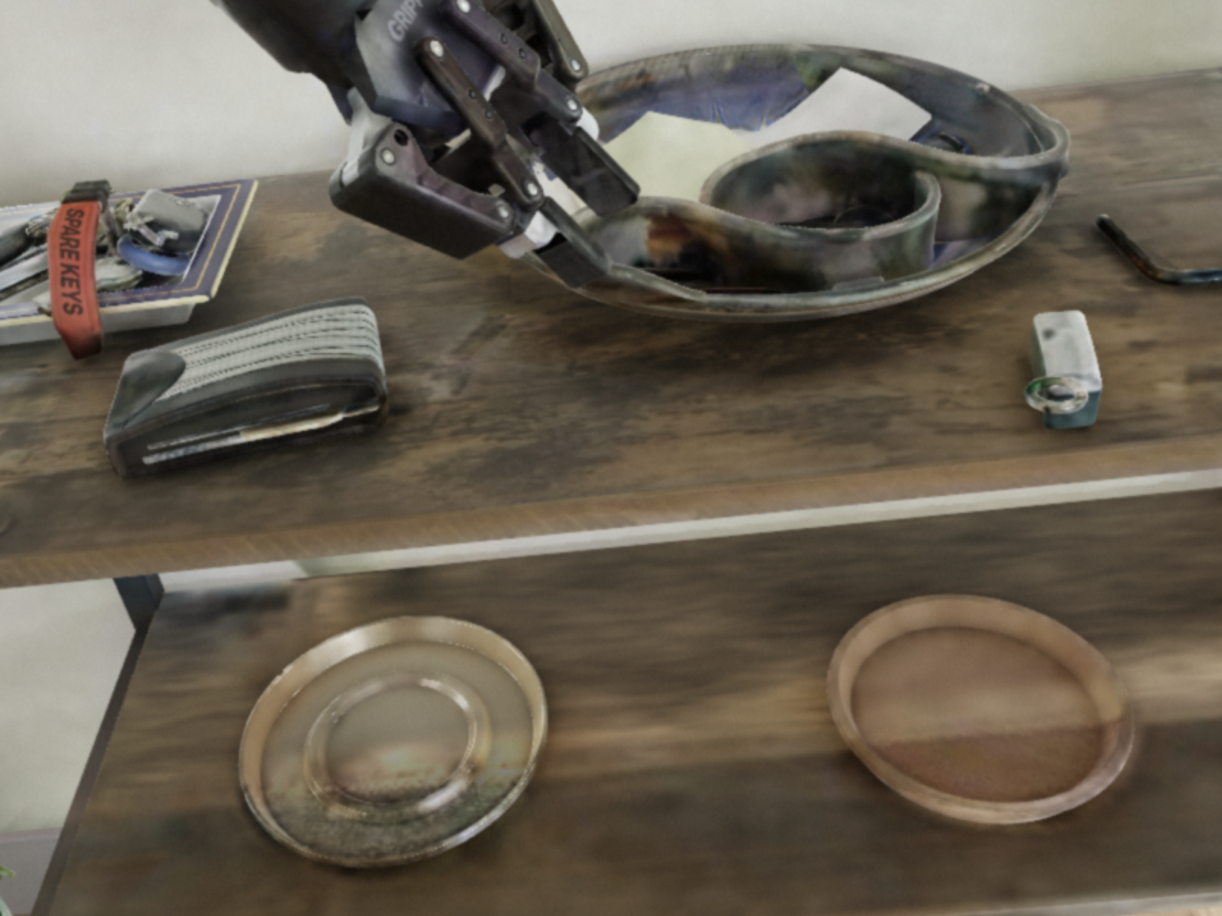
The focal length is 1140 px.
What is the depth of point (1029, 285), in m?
0.512
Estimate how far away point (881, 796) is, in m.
0.693
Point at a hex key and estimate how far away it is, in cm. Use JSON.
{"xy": [1183, 279], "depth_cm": 49.3}
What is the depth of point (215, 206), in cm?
63.1
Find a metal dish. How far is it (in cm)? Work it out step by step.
Position in the image: (400, 715)
Edges: (243, 791), (542, 692)
Apparent size = sqrt((542 - 243)**2 + (791 - 692)**2) = 315 px
True size ~ 20.4 cm
Depth = focal length * true size / apparent size = 1140 * 20.4 / 315 = 73.8 cm
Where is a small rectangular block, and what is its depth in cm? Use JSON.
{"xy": [1058, 387], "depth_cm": 41.5}
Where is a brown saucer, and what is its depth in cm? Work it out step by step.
Position in the image: (1059, 734)
Edges: (831, 709), (1132, 709)
Apparent size = 1132 - 831 = 301 px
True size ~ 17.9 cm
Depth = focal length * true size / apparent size = 1140 * 17.9 / 301 = 67.8 cm
